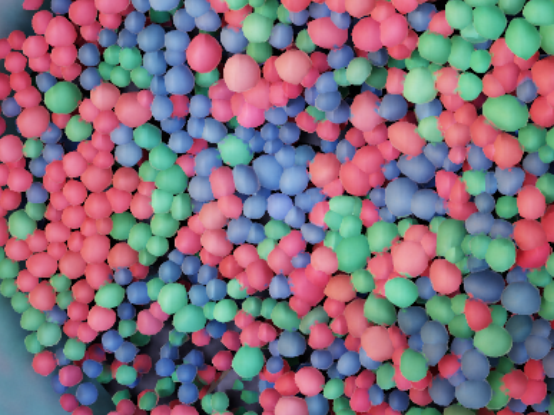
1. Can you tell how far the colorful beads at column 274, row 189 is from the camera? No need to be exact.
The colorful beads at column 274, row 189 have a depth from the camera of 27 centimetres.
2. How far off is the surface at column 430, row 246 from whoever took this picture? No need to be exact.
The camera's distance to the surface at column 430, row 246 comes out to 25 centimetres.
3. how far is it the surface at column 19, row 60 to the colorful beads at column 274, row 189
No need to be exact.
The 3D distance between the surface at column 19, row 60 and the colorful beads at column 274, row 189 comes to 6 centimetres.
4. What depth does the camera see the surface at column 350, row 162 at? No need to be exact.
The surface at column 350, row 162 has a depth from the camera of 26 centimetres.
5. Estimate how far from the lens the surface at column 377, row 93 is. No need to be exact.
The photo places the surface at column 377, row 93 at a depth of 26 centimetres.
6. What's the distance between the surface at column 521, row 374 and the surface at column 350, row 162? No need to be exact.
The direct distance between the surface at column 521, row 374 and the surface at column 350, row 162 works out to 6 centimetres.
